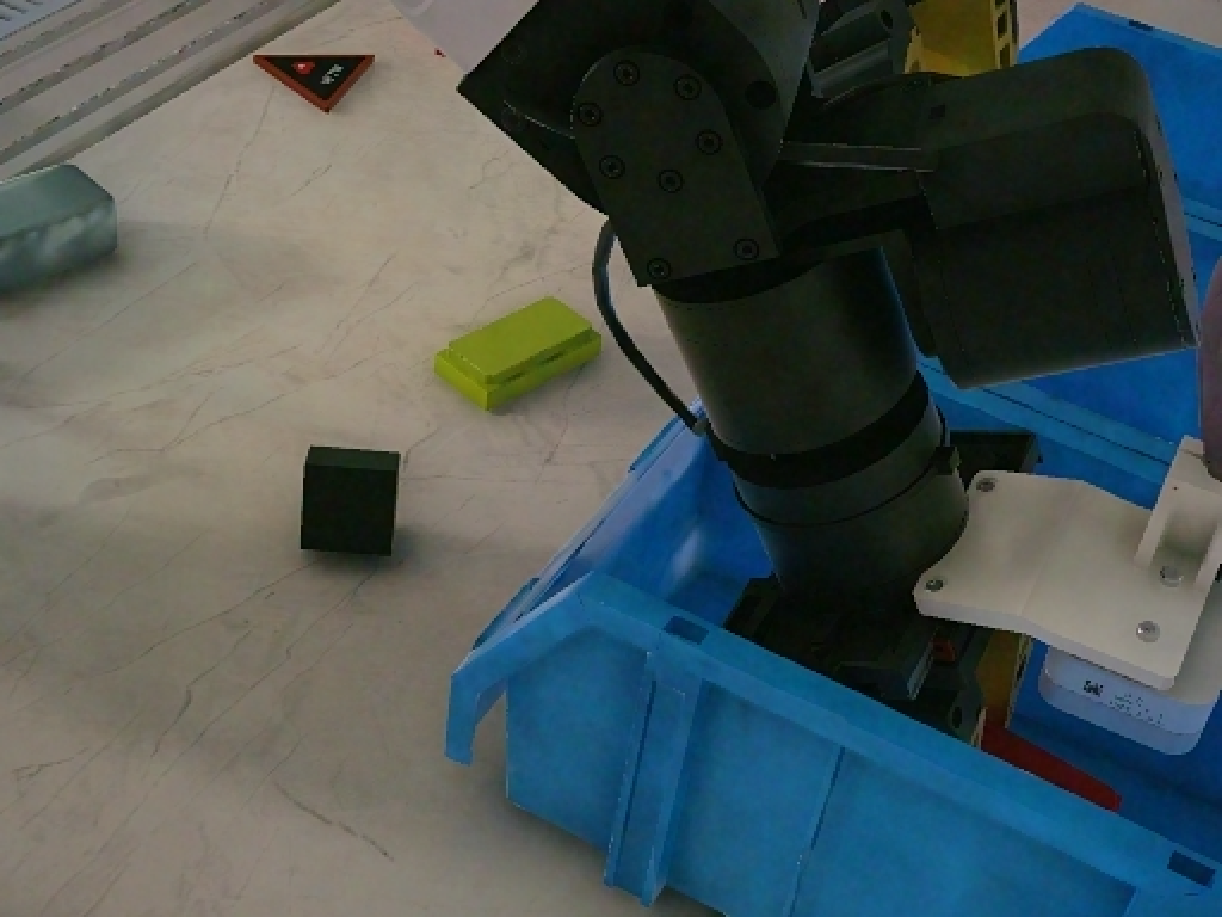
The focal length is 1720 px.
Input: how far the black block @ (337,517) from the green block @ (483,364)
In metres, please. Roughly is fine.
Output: 0.11 m
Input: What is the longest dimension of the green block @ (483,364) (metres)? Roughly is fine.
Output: 0.06 m
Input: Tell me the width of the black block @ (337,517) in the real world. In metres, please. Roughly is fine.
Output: 0.03 m
